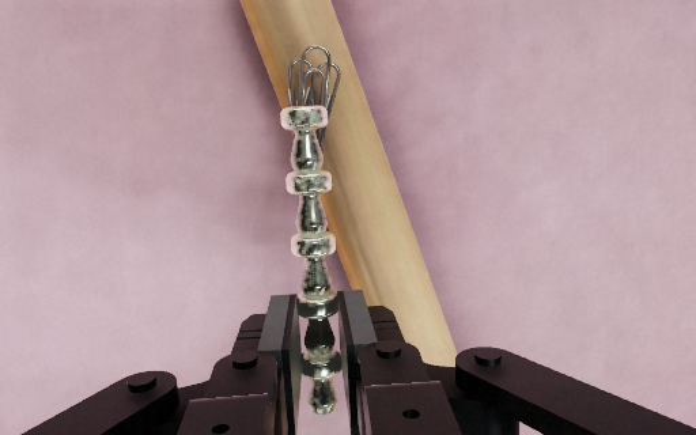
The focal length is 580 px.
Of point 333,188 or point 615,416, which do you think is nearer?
point 615,416

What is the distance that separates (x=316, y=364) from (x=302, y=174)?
0.049 metres

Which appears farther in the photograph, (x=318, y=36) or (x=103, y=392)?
(x=318, y=36)

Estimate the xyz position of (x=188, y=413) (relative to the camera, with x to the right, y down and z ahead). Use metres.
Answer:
(-0.024, 0.029, 0.087)

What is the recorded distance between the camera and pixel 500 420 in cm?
10.5

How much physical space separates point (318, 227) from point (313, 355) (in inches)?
1.37

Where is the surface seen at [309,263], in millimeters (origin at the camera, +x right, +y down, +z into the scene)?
(-10, 12, 150)

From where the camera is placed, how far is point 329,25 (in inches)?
6.63

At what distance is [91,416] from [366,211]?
9.9cm

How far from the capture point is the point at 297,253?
0.483 ft

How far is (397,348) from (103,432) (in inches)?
2.08

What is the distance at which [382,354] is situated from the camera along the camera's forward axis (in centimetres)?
11.2

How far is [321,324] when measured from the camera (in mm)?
152

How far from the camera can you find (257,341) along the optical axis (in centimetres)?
13.4

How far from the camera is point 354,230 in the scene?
17.7 centimetres

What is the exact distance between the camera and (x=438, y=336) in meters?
0.187
